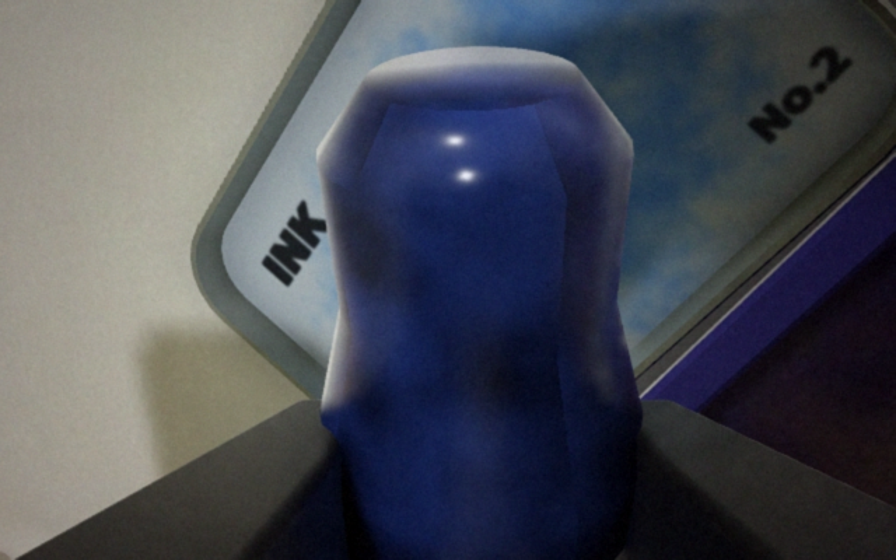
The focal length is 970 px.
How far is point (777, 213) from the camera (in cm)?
12.8
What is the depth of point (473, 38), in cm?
13.5
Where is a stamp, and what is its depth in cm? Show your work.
Pixel: (480, 451)
Edges: (338, 305), (617, 302)
Size in pixels = sqrt((617 - 338)^2 + (305 - 302)^2) = 279 px
Actual size: about 1.6 cm
Depth = focal length * actual size / size in pixels = 970 * 1.6 / 279 = 5.6 cm
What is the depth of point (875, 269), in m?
0.122
